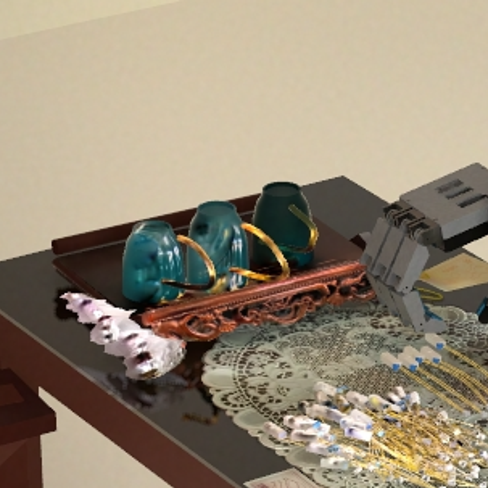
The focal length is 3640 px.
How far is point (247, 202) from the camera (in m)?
4.57
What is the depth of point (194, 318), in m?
4.28
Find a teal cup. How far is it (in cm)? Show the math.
Position in the image: (215, 235)
Edge pixels: (223, 201), (247, 282)
Size in pixels = sqrt((247 - 223)^2 + (282 - 201)^2) = 84 px
True size ≈ 10.2 cm
Distance from the camera = focal length * true size / size in pixels = 3640 * 10.2 / 84 = 442.0 cm
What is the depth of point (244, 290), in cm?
432.0
